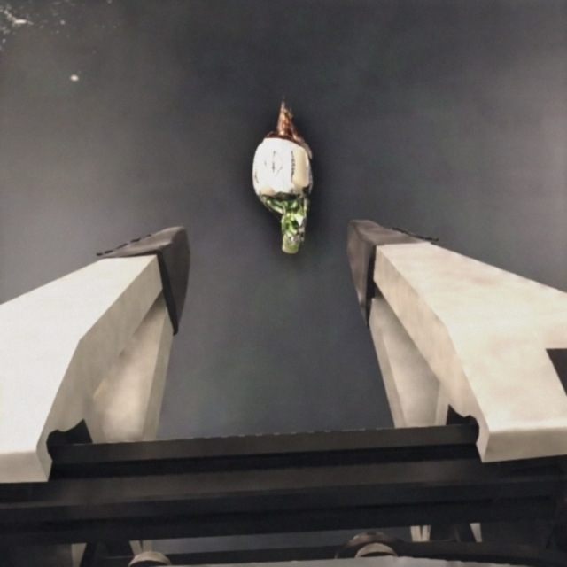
Input: What's the extra depth of the candy at (x=289, y=137) beyond pixel (x=493, y=488)?
Output: 15.5 cm
Input: What is the distance between the camera and pixel (x=260, y=138)?
Output: 25.5 cm
Input: For this image, determine the depth of pixel (x=38, y=60).
Output: 27.4 cm
Input: is pixel (x=201, y=546) more distant from the lens than pixel (x=260, y=202)
Yes or no?
Output: no
Input: Please report the distance between the lens and pixel (x=119, y=323).
Output: 11.2 cm
